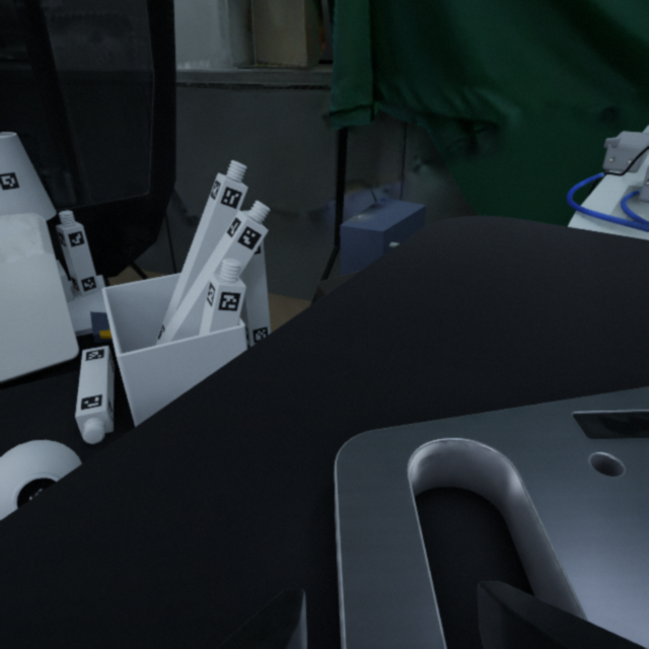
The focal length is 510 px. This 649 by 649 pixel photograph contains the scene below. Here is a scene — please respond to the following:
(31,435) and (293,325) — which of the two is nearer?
(293,325)

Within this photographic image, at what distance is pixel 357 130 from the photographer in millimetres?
1492

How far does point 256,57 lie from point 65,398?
51.58 inches

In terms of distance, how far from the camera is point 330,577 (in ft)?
0.437

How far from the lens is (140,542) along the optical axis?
0.144 m

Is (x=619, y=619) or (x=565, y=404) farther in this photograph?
(x=565, y=404)

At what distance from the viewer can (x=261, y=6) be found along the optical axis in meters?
1.464

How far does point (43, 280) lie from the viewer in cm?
66.0

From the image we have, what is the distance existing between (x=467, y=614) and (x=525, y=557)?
0.071 feet

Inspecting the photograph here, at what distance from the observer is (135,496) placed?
158mm

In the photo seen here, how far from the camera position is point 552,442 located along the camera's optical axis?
0.480ft

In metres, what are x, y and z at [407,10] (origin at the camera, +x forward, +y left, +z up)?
(1.214, -0.196, 0.746)

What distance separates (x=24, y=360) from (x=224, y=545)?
575 mm

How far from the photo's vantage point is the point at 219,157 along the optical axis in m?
1.720

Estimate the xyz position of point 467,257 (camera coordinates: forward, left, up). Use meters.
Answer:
(0.314, -0.088, 0.042)

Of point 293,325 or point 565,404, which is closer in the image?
point 565,404

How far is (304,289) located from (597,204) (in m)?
1.393
